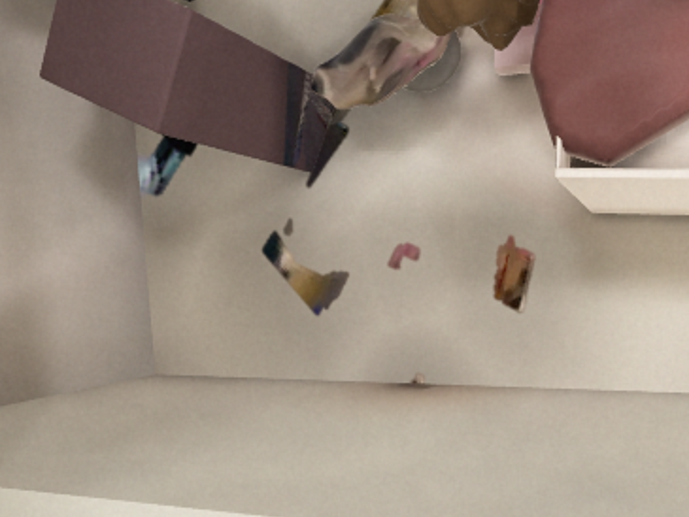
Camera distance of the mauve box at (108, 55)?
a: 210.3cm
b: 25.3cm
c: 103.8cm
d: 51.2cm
d: 51.2cm

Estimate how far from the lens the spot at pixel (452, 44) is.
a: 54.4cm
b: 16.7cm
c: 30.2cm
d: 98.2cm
a: 54.4cm

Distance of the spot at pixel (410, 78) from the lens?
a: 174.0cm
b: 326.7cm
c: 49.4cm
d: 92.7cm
c: 49.4cm

